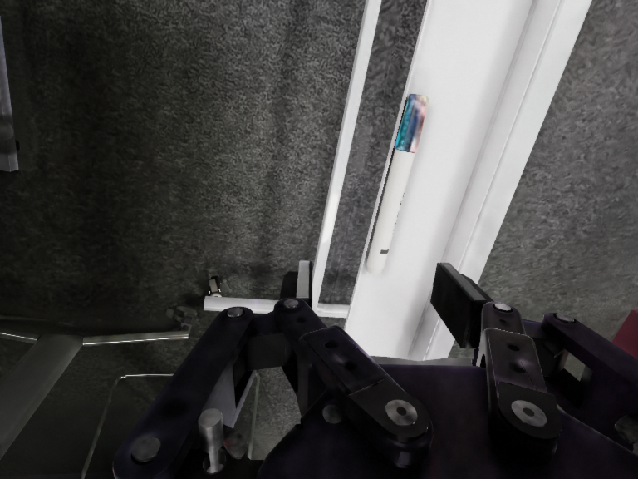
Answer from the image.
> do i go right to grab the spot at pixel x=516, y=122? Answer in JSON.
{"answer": true}
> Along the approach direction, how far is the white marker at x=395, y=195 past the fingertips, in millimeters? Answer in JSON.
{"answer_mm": 86}
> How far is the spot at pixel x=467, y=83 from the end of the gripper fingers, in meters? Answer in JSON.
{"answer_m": 0.165}
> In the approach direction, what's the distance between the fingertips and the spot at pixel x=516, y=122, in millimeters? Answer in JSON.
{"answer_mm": 87}
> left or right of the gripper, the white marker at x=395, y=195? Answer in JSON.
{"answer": "right"}
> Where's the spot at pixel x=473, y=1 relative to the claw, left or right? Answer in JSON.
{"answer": "right"}
